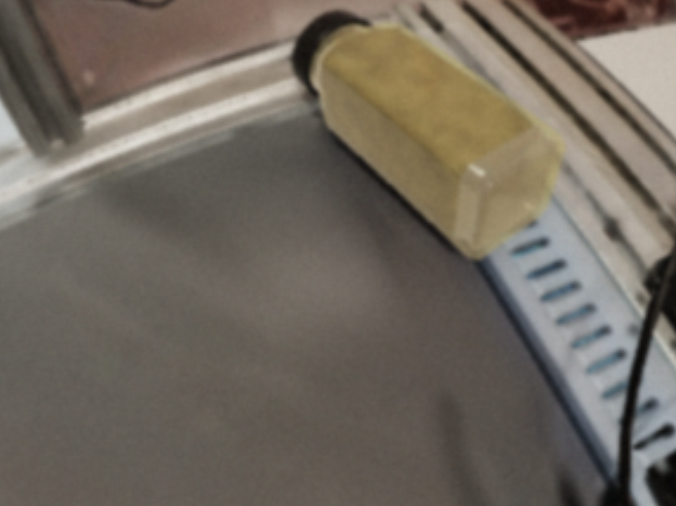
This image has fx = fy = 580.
What's the actual width across the clear jar located at 407,131? Give it in inches. Round it.
2 inches
